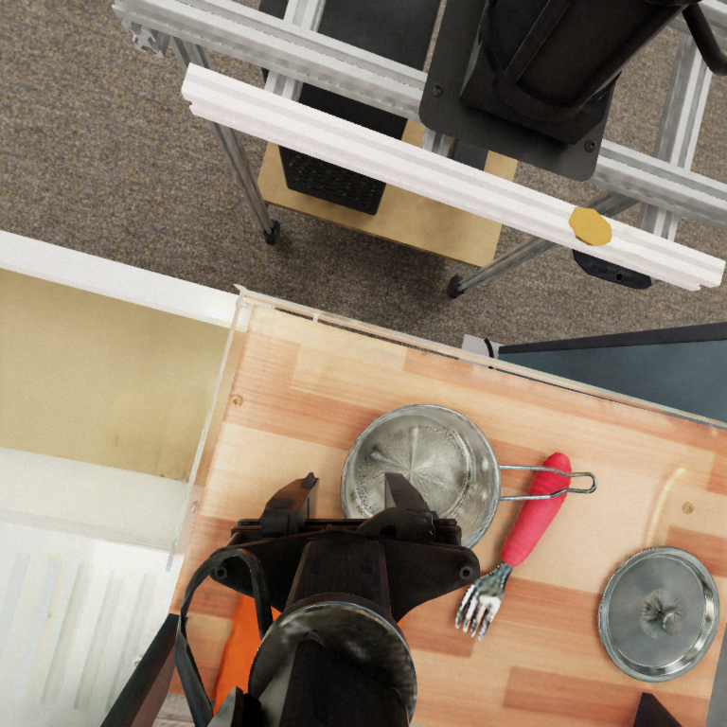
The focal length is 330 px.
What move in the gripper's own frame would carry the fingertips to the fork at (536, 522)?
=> right: 11.8 centimeters / down: 2.8 centimeters / forward: 2.5 centimeters
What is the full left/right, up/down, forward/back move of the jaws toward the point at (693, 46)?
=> right: 28.0 centimeters / up: 33.7 centimeters / forward: 8.7 centimeters
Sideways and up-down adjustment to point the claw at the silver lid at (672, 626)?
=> right: 21.9 centimeters / down: 10.6 centimeters
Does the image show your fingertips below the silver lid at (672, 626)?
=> no
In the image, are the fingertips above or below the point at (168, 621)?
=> above
